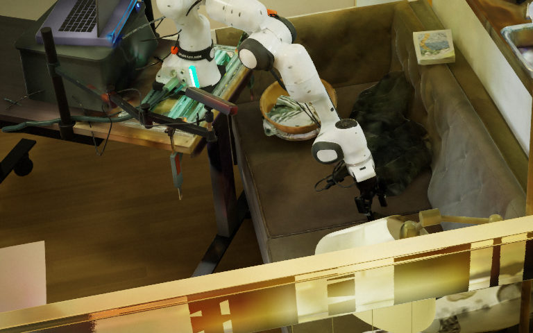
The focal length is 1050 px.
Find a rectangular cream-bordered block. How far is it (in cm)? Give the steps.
Position in the image: (432, 50)
Edge pixels: (415, 48), (453, 45)
Span in the image = √((453 - 415)² + (48 - 45)²) = 38 px
Physical span ≈ 13.3 cm
Depth = focal length · physical span / span in the image = 1050 · 13.3 / 38 = 367.5 cm
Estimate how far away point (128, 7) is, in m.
3.640
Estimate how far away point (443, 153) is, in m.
3.574
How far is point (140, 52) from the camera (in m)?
3.764
